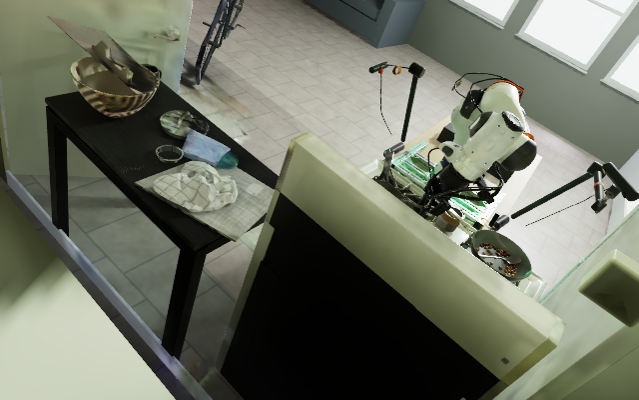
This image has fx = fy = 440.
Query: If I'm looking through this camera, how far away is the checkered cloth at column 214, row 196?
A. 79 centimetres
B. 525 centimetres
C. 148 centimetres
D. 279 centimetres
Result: C
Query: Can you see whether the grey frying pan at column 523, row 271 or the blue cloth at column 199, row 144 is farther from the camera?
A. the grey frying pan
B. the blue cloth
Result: B
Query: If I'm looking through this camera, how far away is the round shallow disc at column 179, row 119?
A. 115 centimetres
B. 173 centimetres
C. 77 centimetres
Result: B
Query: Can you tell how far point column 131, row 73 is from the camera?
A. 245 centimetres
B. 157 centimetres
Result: B
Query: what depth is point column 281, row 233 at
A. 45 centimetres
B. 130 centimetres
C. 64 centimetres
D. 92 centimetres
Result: B
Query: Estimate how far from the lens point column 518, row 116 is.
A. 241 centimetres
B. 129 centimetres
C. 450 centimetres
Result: B
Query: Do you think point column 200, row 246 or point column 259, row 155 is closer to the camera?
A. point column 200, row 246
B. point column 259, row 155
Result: A
